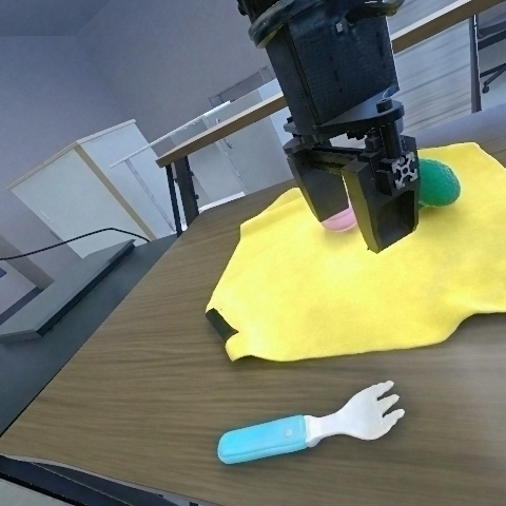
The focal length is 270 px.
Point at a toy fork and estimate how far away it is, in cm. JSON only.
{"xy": [294, 436], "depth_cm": 13.6}
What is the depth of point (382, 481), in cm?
11.6
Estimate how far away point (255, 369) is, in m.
0.19
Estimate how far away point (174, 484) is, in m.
0.15
